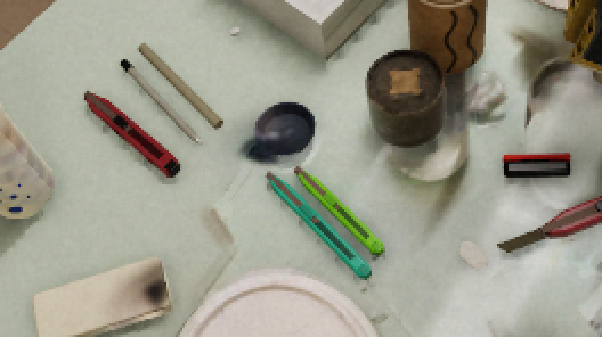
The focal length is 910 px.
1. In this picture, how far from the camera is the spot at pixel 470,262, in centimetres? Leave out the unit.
76.2
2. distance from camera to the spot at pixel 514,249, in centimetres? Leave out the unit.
76.0
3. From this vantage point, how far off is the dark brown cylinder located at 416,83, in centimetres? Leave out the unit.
78.5
